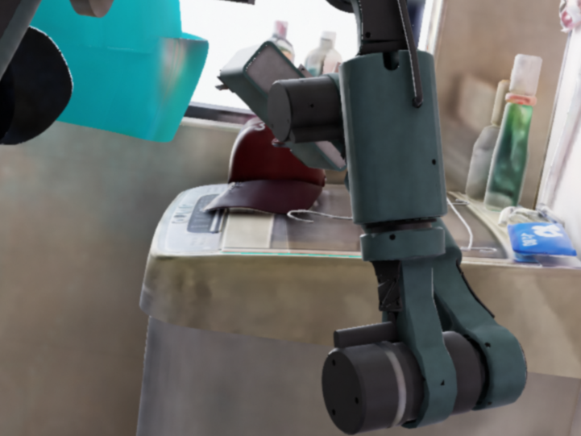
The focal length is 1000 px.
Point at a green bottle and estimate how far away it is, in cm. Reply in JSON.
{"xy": [516, 114], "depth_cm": 134.8}
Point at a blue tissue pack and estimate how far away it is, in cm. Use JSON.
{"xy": [537, 237], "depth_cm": 109.6}
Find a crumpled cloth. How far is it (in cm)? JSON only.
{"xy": [577, 2], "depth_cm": 120.3}
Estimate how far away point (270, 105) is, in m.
0.88
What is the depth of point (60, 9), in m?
1.35
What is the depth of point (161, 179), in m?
1.53
